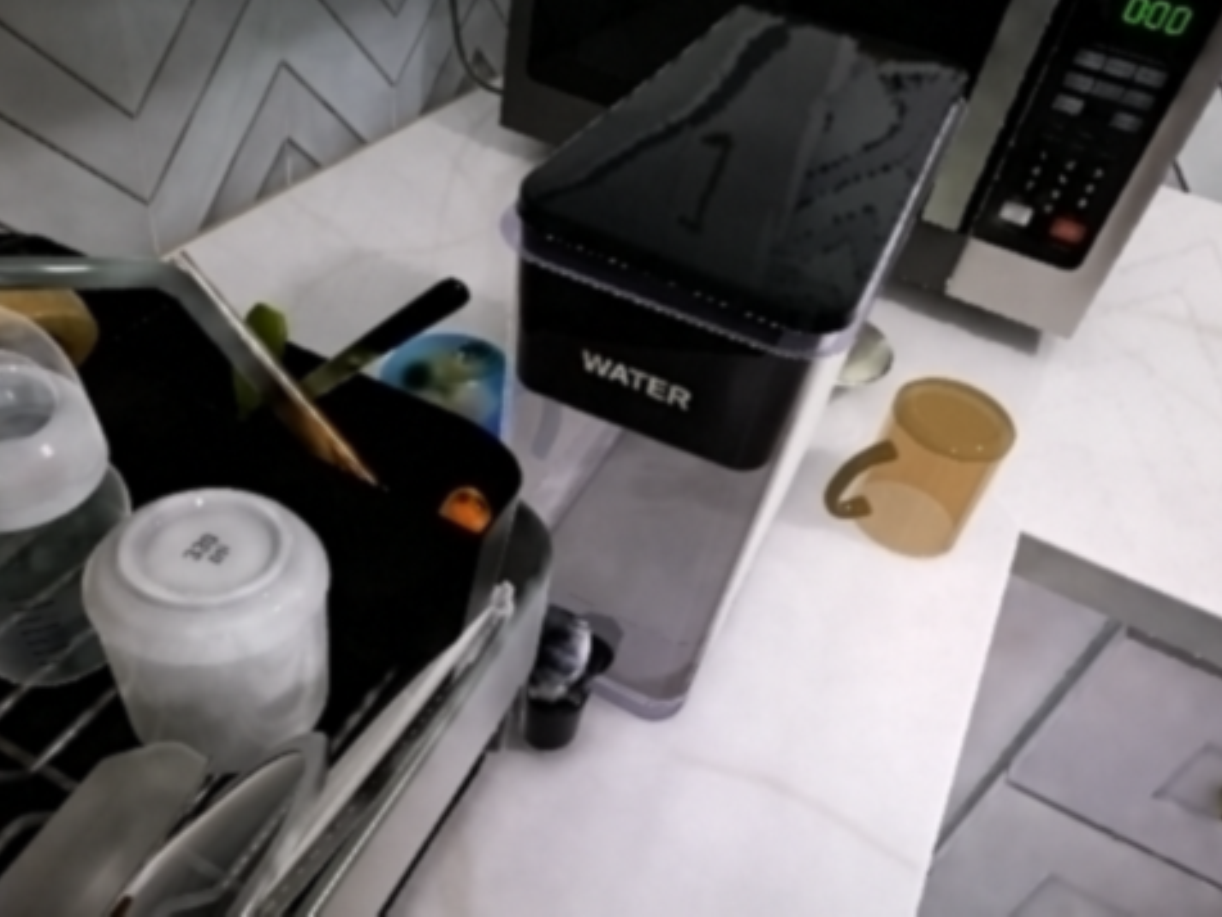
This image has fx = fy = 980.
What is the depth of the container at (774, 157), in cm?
41.1
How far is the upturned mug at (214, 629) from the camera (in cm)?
33.8
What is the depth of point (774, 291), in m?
0.321
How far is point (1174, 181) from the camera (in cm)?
107.8
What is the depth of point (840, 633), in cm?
55.5
